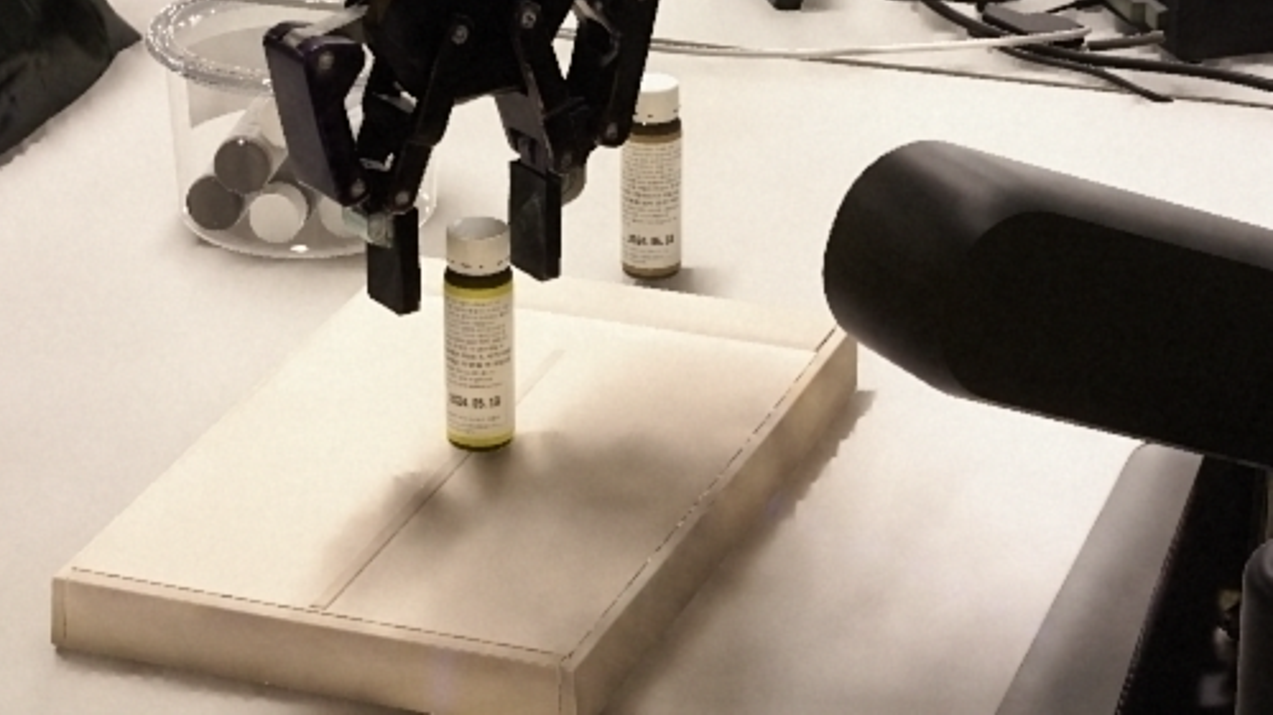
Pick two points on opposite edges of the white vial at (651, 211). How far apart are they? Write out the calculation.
True size ≈ 6.3 cm
Opposite edges: (651, 122), (651, 280)
Apparent size = 280 - 122 = 158 px
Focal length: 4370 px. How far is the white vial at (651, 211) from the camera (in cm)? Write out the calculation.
Depth = focal length · true size / apparent size = 4370 · 6.3 / 158 = 174.2 cm
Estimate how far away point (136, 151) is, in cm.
181.3
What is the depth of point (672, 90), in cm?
164.8
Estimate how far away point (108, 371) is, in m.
1.600
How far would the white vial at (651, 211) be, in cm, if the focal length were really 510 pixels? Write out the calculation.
Depth = focal length · true size / apparent size = 510 · 6.3 / 158 = 20.3 cm
